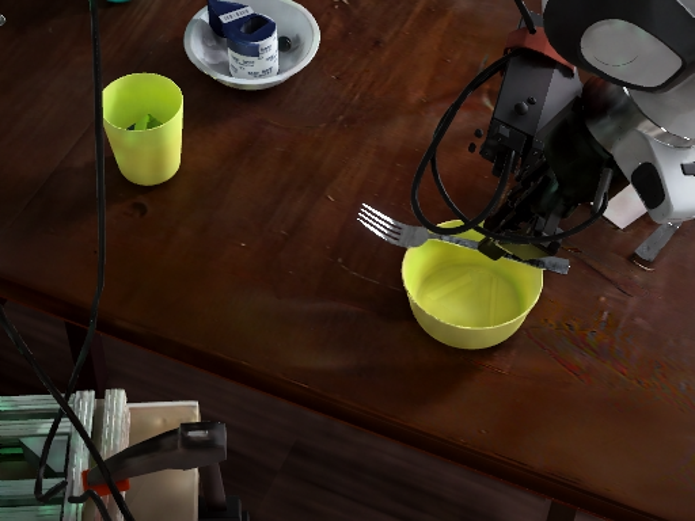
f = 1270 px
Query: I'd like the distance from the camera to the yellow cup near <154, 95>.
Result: 118.9 cm
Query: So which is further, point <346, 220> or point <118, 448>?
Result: point <346, 220>
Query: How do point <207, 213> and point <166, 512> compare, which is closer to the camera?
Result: point <166, 512>
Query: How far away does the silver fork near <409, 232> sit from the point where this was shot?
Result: 110.2 cm
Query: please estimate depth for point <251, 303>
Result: 111.2 cm
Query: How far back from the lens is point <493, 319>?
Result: 110.0 cm
